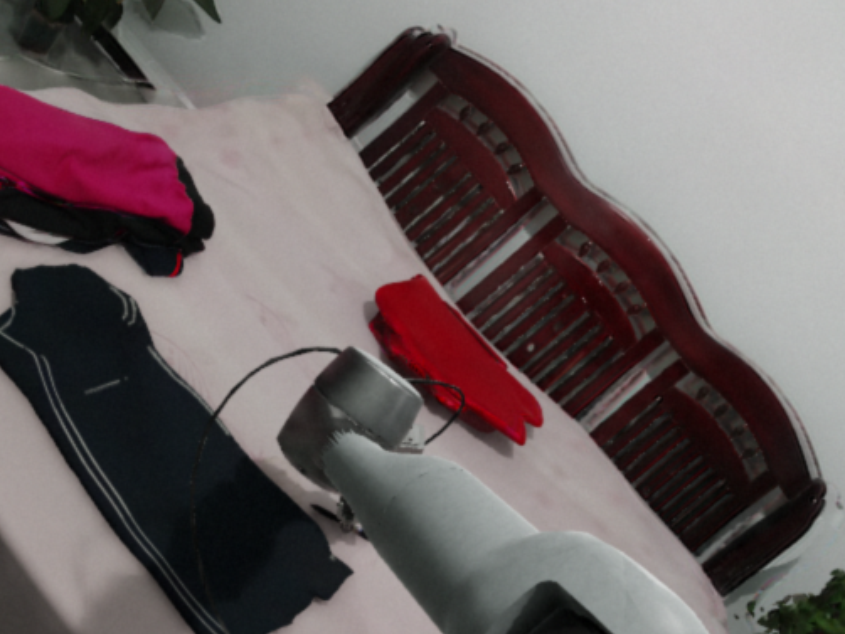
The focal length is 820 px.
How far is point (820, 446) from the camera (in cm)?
202.6
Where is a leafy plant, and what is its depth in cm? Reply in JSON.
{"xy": [822, 631], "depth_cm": 157.7}
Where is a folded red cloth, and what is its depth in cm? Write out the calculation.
Location: (494, 396)
Endpoints: (379, 287), (524, 443)
Apparent size = √((524 - 379)² + (443 - 287)²) = 213 px
True size ≈ 45.3 cm
Depth = focal length · true size / apparent size = 820 · 45.3 / 213 = 174.4 cm
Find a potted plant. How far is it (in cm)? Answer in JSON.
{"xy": [54, 12], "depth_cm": 214.4}
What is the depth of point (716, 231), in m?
2.00
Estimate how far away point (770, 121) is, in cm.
185.2
